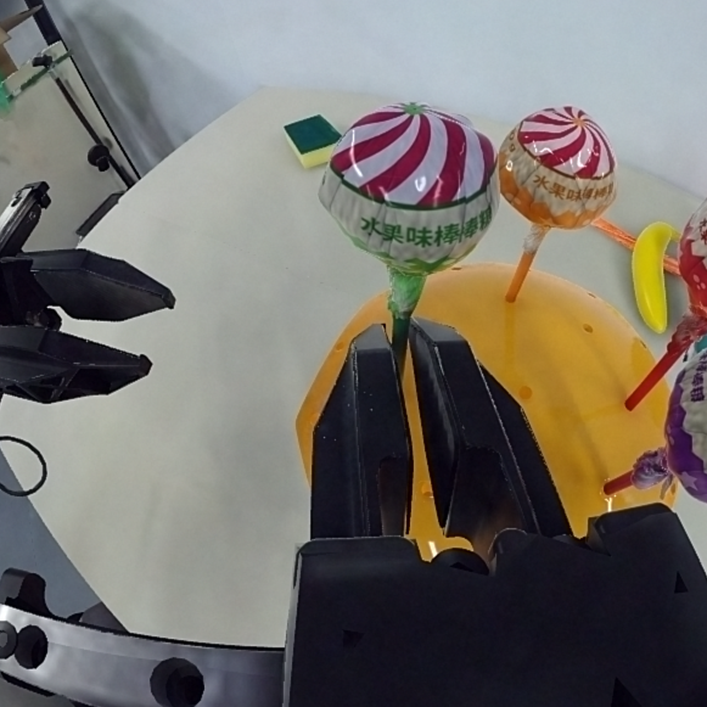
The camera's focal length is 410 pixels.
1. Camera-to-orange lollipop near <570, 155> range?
6.2 centimetres.
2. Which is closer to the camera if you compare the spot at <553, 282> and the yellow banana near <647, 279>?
The spot at <553, 282>.
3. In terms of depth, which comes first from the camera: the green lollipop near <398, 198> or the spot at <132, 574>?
The green lollipop near <398, 198>.
